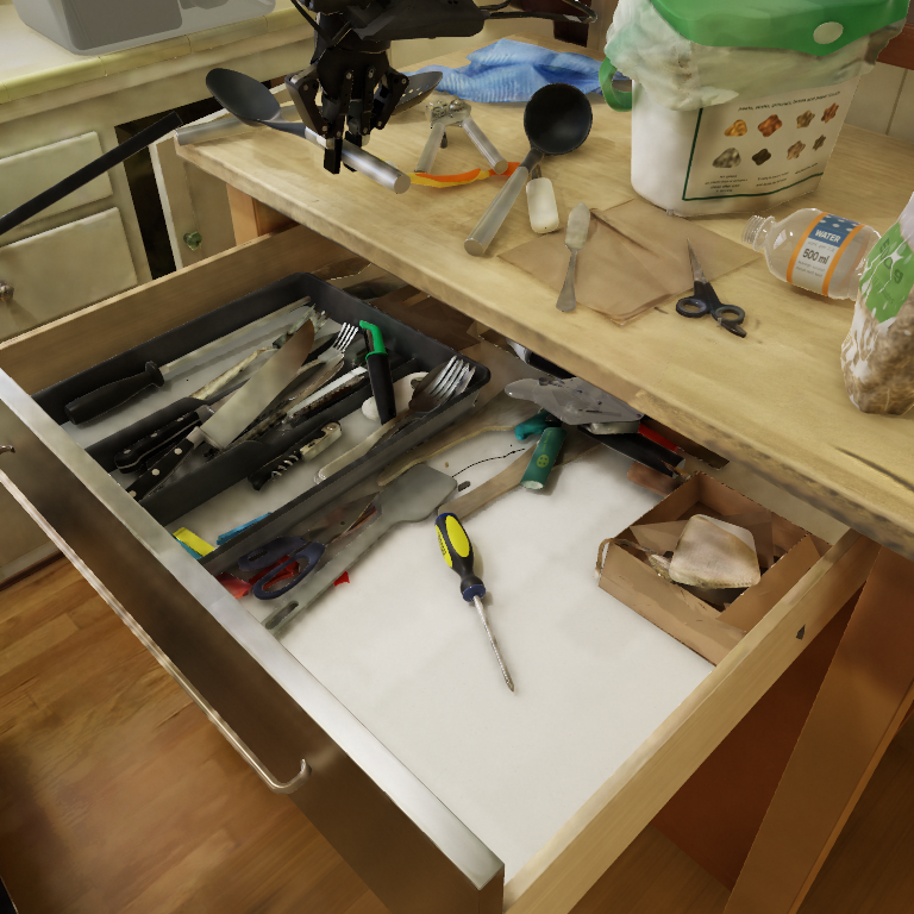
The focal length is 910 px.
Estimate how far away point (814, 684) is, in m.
1.283
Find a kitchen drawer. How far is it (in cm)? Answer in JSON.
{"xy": [32, 286], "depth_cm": 151.9}
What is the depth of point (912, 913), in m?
1.301
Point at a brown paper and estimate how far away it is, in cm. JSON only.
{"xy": [630, 244], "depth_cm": 93.4}
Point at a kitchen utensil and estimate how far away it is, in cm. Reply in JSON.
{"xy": [246, 91], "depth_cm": 108.0}
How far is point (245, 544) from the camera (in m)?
0.853
